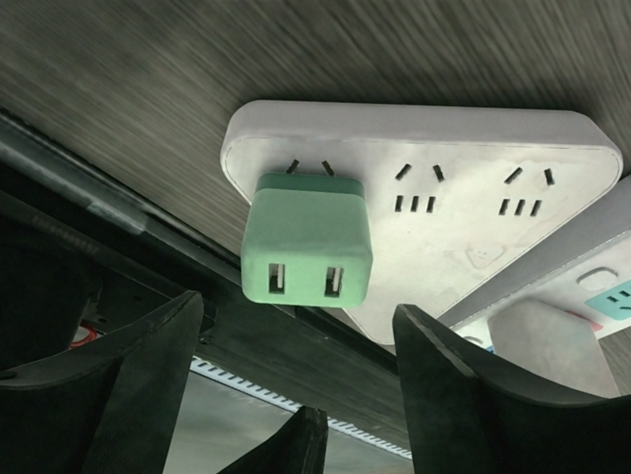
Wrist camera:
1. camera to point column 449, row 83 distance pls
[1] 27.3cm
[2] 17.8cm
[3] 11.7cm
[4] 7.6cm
2
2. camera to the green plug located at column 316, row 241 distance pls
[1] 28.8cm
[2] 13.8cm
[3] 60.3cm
2
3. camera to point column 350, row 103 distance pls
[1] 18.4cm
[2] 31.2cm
1
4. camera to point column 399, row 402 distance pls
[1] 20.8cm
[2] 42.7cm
2
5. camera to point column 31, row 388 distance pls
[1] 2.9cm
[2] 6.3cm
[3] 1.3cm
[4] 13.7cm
2
